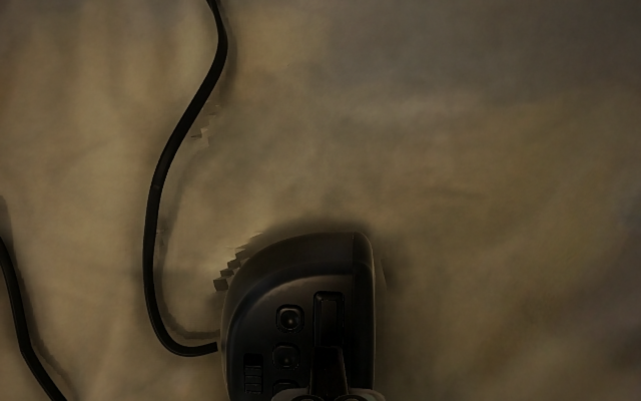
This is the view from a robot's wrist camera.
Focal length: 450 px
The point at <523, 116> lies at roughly 7.8 in from the camera.
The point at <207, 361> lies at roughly 8.6 in from the camera.
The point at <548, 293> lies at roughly 8.0 in from the camera.
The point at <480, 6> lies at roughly 7.5 in from the camera.
